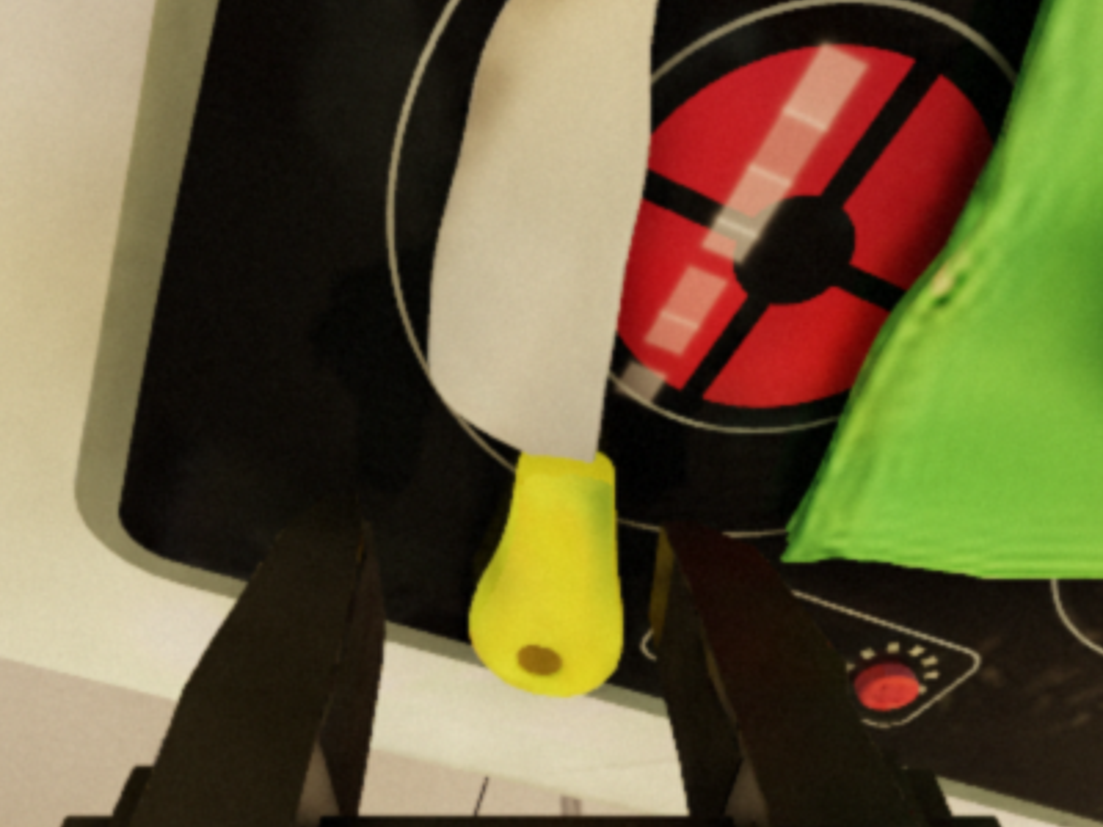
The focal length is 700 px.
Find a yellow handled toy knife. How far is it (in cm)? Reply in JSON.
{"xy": [580, 48], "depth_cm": 7.8}
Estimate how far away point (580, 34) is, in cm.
7.7
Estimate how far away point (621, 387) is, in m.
0.107
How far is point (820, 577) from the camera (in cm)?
13.0
